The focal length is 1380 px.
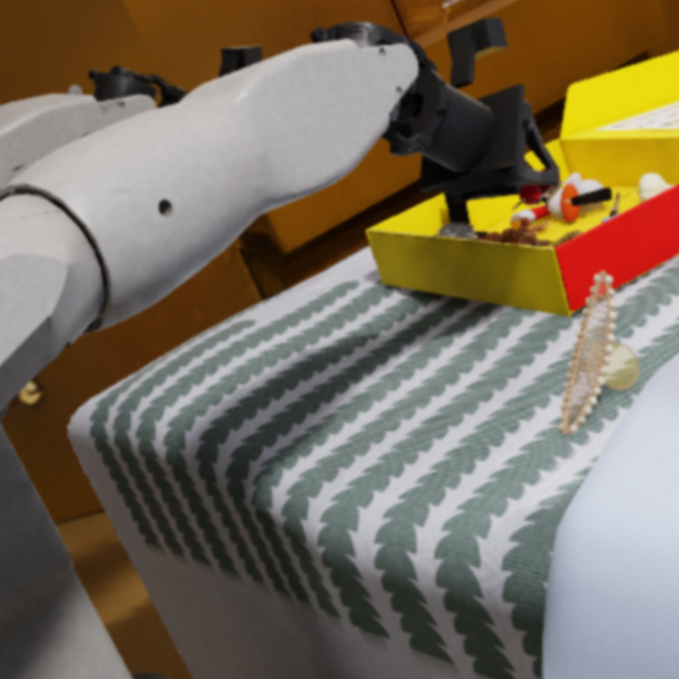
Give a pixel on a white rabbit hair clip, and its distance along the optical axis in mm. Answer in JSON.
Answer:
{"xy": [565, 198], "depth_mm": 1370}

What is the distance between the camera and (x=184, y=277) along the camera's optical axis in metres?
0.824

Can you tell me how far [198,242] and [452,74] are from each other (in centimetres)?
36.2

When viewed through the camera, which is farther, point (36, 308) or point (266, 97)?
point (266, 97)

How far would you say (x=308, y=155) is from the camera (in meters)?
0.889

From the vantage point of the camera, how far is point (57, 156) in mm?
786

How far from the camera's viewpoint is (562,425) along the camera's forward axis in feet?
3.114

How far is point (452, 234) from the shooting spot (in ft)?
4.681

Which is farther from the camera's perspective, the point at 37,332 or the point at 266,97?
the point at 266,97

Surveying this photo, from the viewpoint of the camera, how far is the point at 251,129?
2.820 feet

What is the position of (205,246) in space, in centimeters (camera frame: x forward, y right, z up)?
(82.2, -8.0, 5.5)

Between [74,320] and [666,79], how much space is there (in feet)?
3.301

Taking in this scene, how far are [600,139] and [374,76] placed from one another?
1.807 ft

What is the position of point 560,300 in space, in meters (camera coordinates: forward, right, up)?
(1.134, 0.183, 0.033)

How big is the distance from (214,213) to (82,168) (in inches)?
3.37

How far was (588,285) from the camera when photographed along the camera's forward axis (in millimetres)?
1133

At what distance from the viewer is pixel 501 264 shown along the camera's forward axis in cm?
119.8
